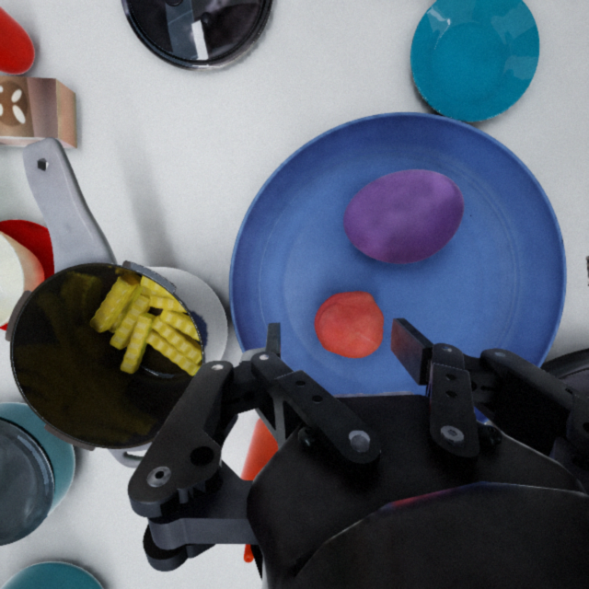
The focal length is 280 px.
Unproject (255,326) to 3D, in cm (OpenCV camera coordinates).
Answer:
(-3.2, 2.6, 22.8)

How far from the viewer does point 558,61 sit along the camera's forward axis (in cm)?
22.3

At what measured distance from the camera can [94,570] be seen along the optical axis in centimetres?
26.9

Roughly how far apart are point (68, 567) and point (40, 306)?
0.272 m

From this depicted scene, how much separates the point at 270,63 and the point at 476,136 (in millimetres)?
169

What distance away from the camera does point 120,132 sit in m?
0.228

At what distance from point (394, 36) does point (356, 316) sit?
227mm

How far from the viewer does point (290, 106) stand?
0.226 m

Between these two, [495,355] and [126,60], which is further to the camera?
[126,60]

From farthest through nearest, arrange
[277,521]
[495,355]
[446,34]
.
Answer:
1. [446,34]
2. [495,355]
3. [277,521]

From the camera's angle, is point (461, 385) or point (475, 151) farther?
point (475, 151)

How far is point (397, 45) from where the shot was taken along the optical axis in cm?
22.2

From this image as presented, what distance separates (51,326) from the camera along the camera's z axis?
0.599 feet

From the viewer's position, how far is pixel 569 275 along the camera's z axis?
0.240 metres

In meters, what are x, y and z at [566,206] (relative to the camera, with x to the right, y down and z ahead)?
(0.231, -0.075, 0.235)

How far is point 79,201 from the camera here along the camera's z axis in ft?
0.526

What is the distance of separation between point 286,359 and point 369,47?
264 millimetres
